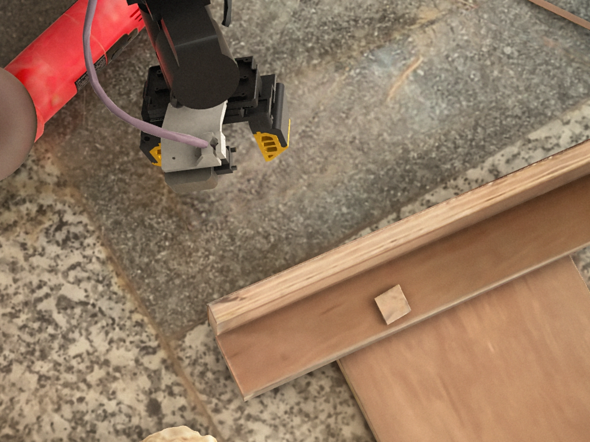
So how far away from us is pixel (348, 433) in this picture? 1.77 m
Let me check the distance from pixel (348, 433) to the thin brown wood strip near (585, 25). 0.49 m
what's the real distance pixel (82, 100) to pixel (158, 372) 0.29 m
